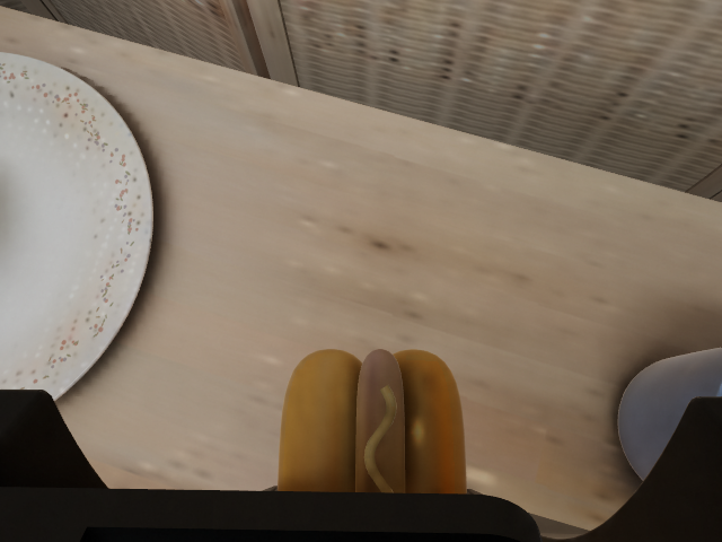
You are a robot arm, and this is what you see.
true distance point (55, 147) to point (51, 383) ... 15.3cm
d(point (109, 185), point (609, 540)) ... 35.8cm
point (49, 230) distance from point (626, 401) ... 35.7cm
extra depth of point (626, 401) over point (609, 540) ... 25.1cm
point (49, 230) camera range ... 36.3cm
